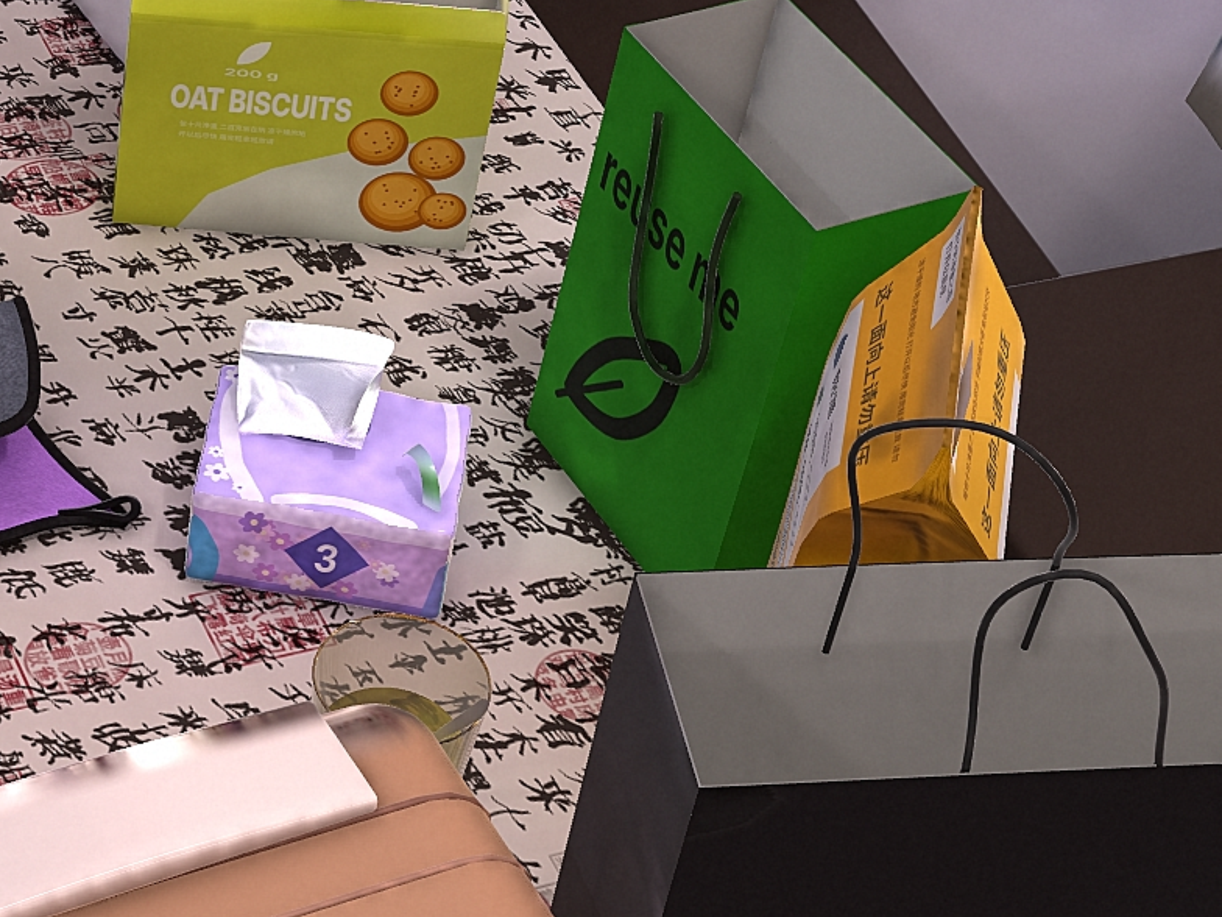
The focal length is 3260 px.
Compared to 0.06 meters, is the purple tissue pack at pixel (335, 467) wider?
yes

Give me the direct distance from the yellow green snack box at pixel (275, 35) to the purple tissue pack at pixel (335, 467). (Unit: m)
0.25 meters

